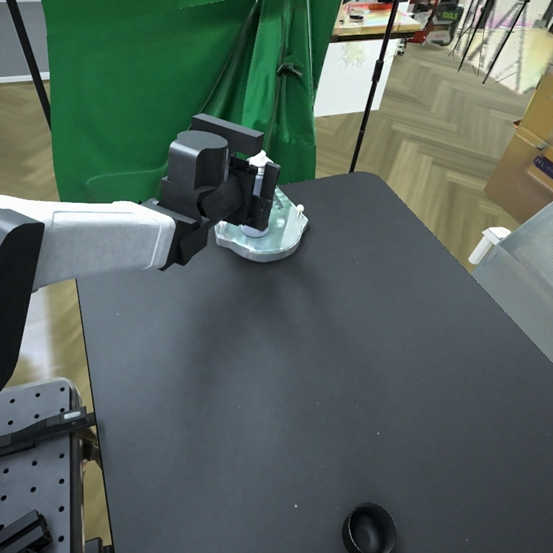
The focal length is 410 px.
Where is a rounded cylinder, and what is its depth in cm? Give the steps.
Location: (366, 537)
Opposite edges: (342, 527), (395, 527)
Size in the image = 395 - 342 = 53 px
Actual size ≈ 5.9 cm
Distance = focal length · actual size / size in the image = 410 · 5.9 / 53 = 45.6 cm
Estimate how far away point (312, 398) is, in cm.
59.7
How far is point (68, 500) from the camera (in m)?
0.470
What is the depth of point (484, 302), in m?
0.753
